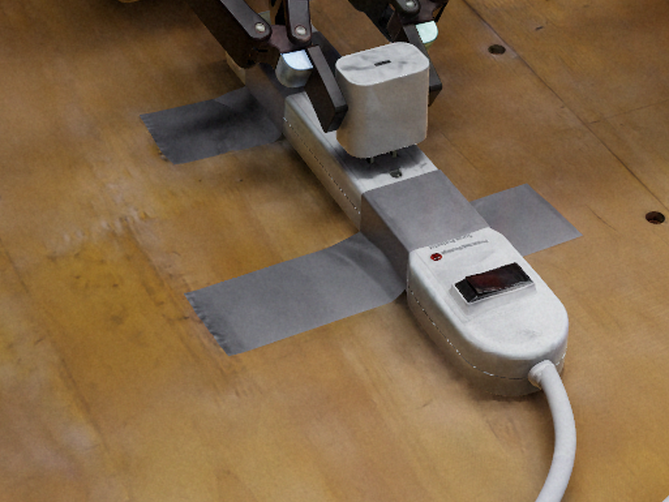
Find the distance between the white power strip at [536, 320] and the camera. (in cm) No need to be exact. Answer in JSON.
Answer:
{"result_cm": 76}
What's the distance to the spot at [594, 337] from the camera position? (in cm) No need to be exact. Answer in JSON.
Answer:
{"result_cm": 79}
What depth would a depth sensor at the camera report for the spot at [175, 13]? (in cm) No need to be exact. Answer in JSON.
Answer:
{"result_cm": 99}
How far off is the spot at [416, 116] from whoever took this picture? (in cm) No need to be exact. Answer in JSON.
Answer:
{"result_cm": 82}
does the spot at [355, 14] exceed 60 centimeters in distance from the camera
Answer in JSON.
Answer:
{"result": true}
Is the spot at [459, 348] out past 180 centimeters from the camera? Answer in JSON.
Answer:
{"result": false}
